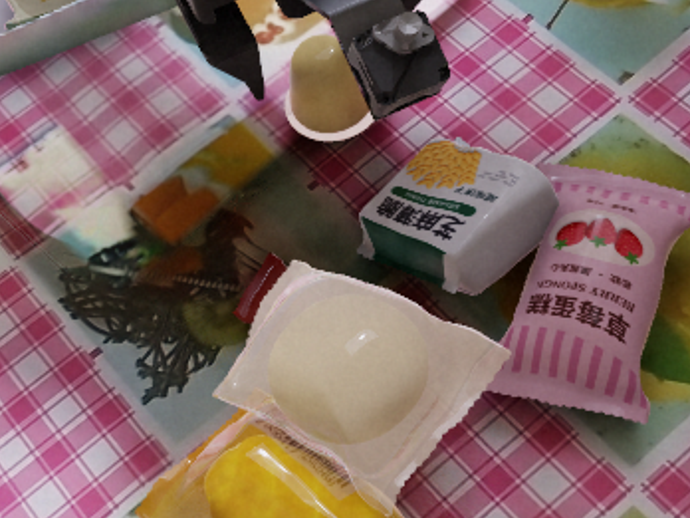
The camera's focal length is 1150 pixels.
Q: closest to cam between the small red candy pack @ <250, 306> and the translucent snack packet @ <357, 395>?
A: the translucent snack packet
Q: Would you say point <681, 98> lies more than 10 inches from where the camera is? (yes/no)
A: yes
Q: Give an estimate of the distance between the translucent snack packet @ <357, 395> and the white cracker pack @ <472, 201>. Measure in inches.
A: roughly 3.9 inches
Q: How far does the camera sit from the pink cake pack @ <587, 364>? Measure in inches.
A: roughly 17.0 inches
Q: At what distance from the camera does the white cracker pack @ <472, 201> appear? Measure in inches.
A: roughly 17.8 inches
